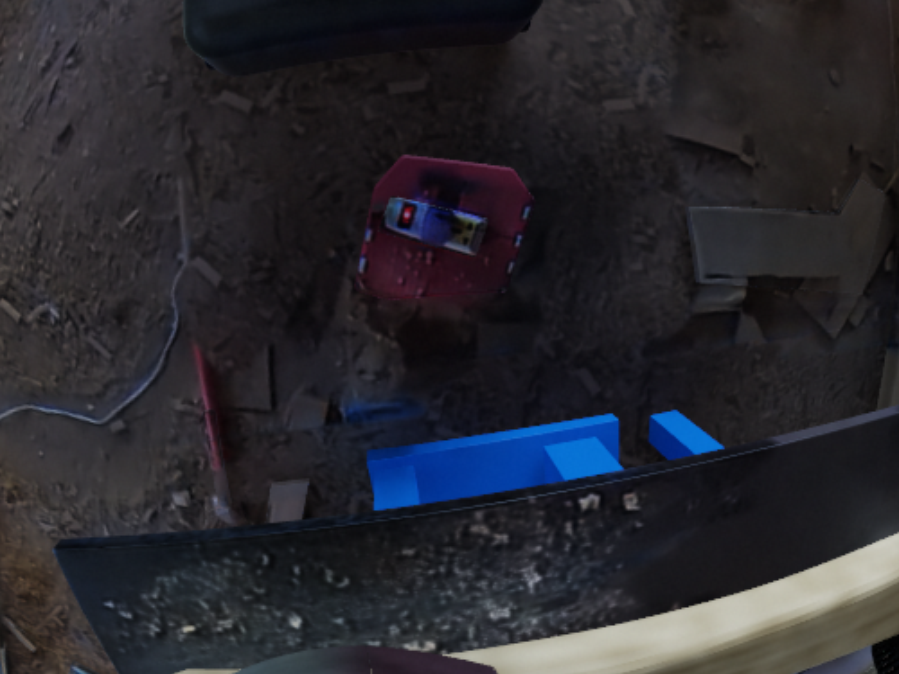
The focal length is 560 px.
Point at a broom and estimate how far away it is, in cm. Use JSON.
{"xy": [220, 516], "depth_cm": 95.7}
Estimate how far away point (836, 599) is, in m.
0.141
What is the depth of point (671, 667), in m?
0.132
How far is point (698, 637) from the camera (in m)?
0.135
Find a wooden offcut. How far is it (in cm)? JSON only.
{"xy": [756, 263], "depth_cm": 98.4}
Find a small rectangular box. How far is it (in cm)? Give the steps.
Pixel: (443, 225)
Endpoints: (384, 213), (481, 238)
Size in the image = sqrt((481 - 384)^2 + (238 - 213)^2) = 100 px
True size: about 12.8 cm
Depth = focal length * true size / size in the image = 560 * 12.8 / 100 = 71.7 cm
